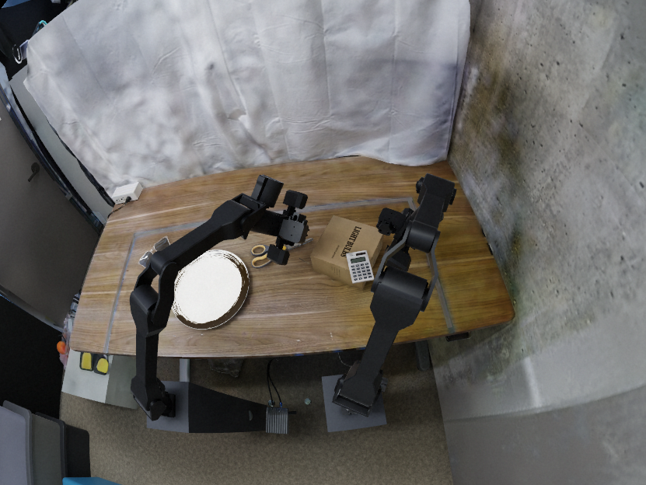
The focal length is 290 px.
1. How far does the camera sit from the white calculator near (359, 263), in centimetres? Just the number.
72
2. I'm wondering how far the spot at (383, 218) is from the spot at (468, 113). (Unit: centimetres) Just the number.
58
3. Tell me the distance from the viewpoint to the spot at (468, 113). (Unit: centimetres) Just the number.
85
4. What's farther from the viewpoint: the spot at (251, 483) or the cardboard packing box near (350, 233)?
spot at (251, 483)
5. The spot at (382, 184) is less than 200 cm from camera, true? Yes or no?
yes
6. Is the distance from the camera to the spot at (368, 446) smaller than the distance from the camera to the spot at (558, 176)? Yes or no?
no
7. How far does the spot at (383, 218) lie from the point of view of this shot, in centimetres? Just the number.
64
